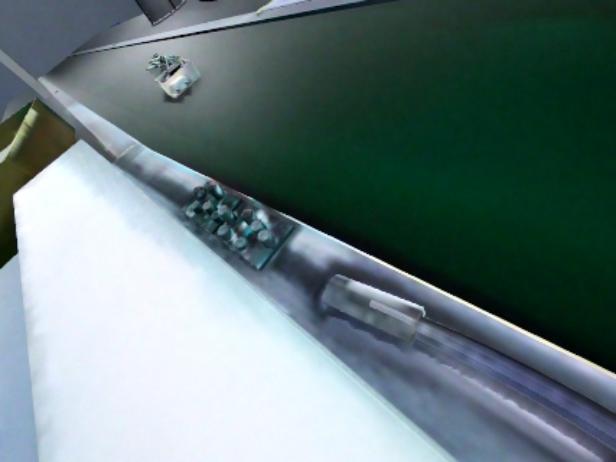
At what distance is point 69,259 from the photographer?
140mm

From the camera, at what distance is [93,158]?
0.721ft

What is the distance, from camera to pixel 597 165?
136mm

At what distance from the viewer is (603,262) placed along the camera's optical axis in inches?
4.51

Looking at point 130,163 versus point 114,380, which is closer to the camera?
point 114,380

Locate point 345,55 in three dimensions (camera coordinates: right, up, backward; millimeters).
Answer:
(38, 183, -290)

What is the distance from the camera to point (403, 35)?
0.268 m

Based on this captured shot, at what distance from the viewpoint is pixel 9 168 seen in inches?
11.13

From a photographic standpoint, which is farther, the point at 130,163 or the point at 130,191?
the point at 130,163

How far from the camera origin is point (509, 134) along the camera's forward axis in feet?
0.532

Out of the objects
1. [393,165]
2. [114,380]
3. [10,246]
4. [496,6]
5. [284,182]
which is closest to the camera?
[114,380]

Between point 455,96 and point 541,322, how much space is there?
154 millimetres

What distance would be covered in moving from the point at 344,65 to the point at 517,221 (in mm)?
226

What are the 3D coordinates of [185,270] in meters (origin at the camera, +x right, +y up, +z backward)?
(-0.047, -0.015, -0.101)

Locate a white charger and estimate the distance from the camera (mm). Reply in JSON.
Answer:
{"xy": [181, 81], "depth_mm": 413}

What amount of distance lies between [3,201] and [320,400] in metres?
0.432

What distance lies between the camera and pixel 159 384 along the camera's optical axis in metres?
0.078
